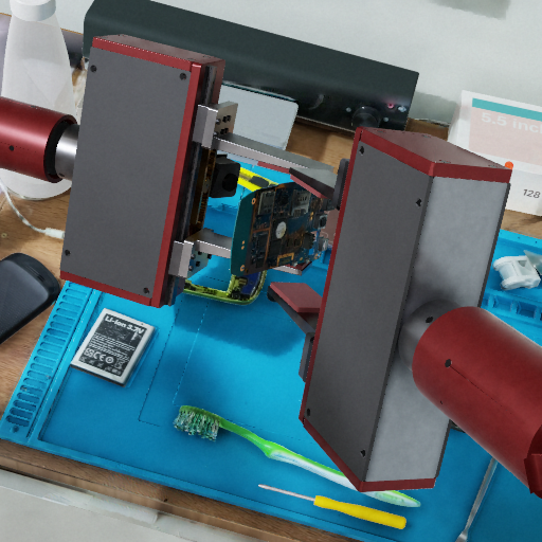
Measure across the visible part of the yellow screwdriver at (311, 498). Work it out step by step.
Real span: about 10.3 cm
Opposite edges: (258, 484), (405, 523)
Span in the image = sqrt((405 - 258)^2 + (523 - 484)^2) = 152 px
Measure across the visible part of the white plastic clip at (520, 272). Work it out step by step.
Real span: about 2.8 cm
Opposite edges: (515, 256), (525, 287)
Span in the image = sqrt((525 - 515)^2 + (287 - 256)^2) = 33 px
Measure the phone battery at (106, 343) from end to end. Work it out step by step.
Real span: about 4.4 cm
Opposite edges: (88, 334), (138, 360)
Span in the image = sqrt((138 - 88)^2 + (360 - 334)^2) = 56 px
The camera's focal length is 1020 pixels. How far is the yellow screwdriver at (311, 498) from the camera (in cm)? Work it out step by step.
Depth = focal length * real span / span in the image = 1020 * 10.3 / 152 = 69.1 cm
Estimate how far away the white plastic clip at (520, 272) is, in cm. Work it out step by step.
Depth = focal length * real span / span in the image = 1020 * 2.8 / 33 = 86.5 cm
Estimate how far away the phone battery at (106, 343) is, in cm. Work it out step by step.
Depth = focal length * real span / span in the image = 1020 * 4.4 / 56 = 80.1 cm
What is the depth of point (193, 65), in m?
0.606
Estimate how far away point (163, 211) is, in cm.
63.7
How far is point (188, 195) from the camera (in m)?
0.637
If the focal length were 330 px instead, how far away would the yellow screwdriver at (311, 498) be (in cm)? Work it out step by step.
Depth = focal length * real span / span in the image = 330 * 10.3 / 152 = 22.4 cm
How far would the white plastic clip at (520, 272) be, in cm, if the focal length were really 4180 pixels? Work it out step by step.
Depth = focal length * real span / span in the image = 4180 * 2.8 / 33 = 354.7 cm
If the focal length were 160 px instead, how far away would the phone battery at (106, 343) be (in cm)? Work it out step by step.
Depth = focal length * real span / span in the image = 160 * 4.4 / 56 = 12.6 cm
